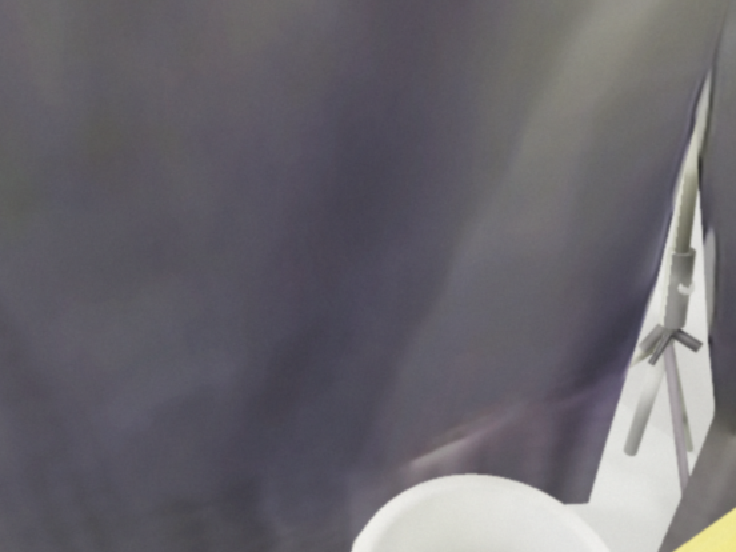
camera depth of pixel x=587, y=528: 8 cm
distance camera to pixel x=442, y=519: 9 cm
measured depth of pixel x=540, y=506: 9 cm
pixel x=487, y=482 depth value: 9 cm
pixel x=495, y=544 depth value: 9 cm
